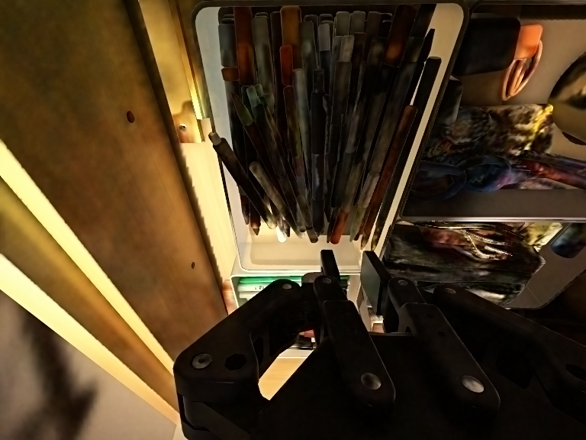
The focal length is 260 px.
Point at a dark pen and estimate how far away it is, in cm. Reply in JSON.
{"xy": [429, 76], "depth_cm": 16.2}
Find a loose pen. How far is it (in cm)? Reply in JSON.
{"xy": [384, 133], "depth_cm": 19.1}
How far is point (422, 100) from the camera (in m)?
0.172
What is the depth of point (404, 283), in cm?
11.9
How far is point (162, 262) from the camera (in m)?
0.231
